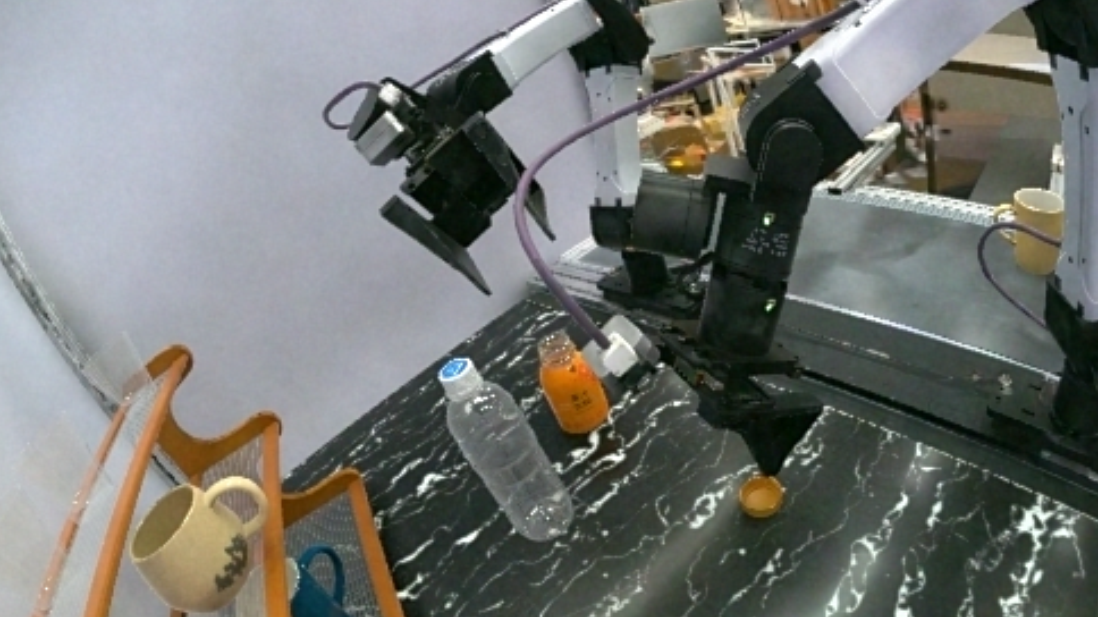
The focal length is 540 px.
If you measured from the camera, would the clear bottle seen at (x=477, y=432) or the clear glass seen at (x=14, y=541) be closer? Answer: The clear glass sits closer.
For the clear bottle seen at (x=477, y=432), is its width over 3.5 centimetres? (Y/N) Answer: Y.
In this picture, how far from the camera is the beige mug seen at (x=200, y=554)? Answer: About 34.9 centimetres.
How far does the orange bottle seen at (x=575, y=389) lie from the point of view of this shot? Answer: Looks like 60.5 centimetres.
